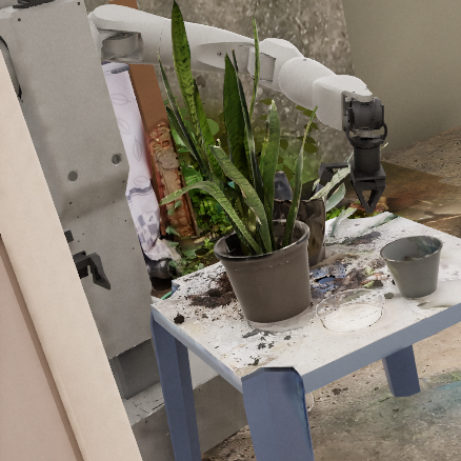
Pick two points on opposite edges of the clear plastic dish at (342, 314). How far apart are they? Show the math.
Physical span ≈ 13.4 cm
Opposite edges: (317, 317), (382, 304)
Apparent span = √((382 − 317)² + (317 − 304)²) = 66 px
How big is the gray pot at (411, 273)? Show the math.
Physical span ≈ 10.5 cm
Opposite edges: (387, 267), (438, 267)
Apparent span = 438 − 387 = 51 px
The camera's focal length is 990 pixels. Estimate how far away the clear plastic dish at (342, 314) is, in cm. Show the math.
Depth = focal length × physical span ÷ apparent span = 990 × 13.4 ÷ 66 = 201.0 cm
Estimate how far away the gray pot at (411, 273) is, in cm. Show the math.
Depth = focal length × physical span ÷ apparent span = 990 × 10.5 ÷ 51 = 203.8 cm
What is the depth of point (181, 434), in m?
2.42
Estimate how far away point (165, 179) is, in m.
3.89
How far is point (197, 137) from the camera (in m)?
2.01
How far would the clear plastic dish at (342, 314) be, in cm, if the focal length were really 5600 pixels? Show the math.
Depth = focal length × physical span ÷ apparent span = 5600 × 13.4 ÷ 66 = 1137.0 cm
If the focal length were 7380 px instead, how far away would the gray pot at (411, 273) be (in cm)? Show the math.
Depth = focal length × physical span ÷ apparent span = 7380 × 10.5 ÷ 51 = 1519.4 cm
